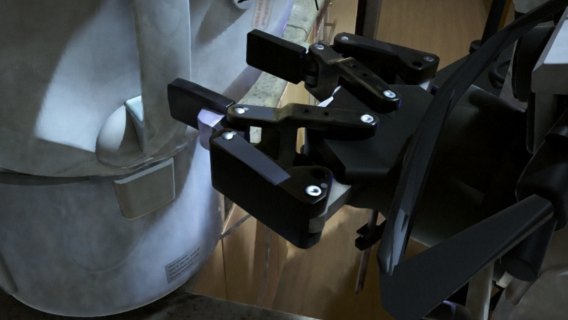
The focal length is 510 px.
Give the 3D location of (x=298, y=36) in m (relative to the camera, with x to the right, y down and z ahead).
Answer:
(0.030, -0.263, 1.083)

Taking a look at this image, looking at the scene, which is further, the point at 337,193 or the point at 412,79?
the point at 412,79

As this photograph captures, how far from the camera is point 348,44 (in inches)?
11.26

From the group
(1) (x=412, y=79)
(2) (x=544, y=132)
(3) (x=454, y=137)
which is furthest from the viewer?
(1) (x=412, y=79)

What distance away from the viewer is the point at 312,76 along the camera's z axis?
0.286 metres

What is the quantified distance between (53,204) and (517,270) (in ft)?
1.228

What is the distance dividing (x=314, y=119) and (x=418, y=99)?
0.061m

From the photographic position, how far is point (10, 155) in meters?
0.302

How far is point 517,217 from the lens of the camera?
0.100 m

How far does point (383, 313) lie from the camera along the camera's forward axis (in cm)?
156.6

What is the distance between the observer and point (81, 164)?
0.340 m

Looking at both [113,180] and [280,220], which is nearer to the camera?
[280,220]

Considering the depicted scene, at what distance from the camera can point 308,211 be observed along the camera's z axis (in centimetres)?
19.2

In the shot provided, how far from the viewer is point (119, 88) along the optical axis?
1.084 feet

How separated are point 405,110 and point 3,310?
1.629 feet

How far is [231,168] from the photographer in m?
0.211

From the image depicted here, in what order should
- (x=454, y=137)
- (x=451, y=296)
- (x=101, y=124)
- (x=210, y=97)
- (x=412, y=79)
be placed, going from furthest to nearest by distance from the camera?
(x=451, y=296)
(x=101, y=124)
(x=412, y=79)
(x=210, y=97)
(x=454, y=137)

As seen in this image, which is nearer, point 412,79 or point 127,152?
point 412,79

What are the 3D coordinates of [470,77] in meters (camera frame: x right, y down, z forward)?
(0.048, -0.021, 0.131)

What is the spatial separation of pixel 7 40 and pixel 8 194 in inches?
6.81

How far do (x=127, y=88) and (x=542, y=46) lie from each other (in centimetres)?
25.9

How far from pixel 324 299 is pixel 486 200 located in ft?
4.828

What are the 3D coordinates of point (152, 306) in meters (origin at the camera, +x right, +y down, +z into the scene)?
(-0.142, 0.158, 0.545)
